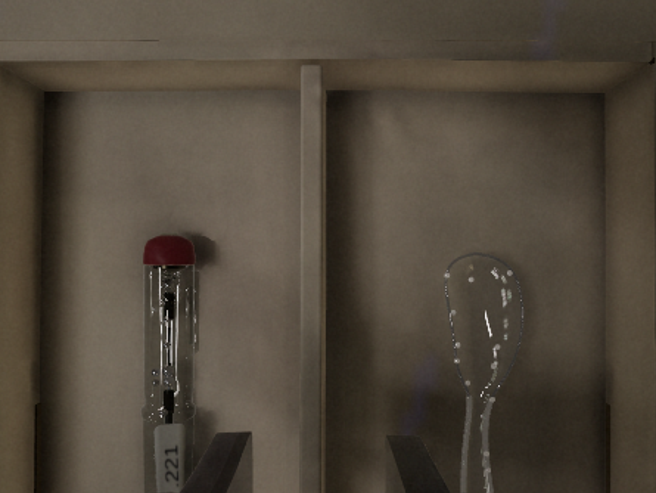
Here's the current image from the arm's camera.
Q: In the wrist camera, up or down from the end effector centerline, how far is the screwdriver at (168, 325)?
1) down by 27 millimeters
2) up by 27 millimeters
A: 2
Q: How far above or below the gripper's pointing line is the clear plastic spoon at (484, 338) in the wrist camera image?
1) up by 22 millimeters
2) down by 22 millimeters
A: 1
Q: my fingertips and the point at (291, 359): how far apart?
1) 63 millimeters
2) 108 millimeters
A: 1
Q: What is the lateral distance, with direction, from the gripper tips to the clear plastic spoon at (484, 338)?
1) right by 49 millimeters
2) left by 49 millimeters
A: 1
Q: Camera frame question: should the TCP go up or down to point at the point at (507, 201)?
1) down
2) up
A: 2
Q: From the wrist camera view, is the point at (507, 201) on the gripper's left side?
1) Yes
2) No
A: 2
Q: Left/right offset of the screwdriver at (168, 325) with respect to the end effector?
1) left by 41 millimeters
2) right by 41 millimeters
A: 1
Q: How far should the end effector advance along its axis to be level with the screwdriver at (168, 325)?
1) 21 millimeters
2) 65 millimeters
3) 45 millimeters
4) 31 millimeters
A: 3
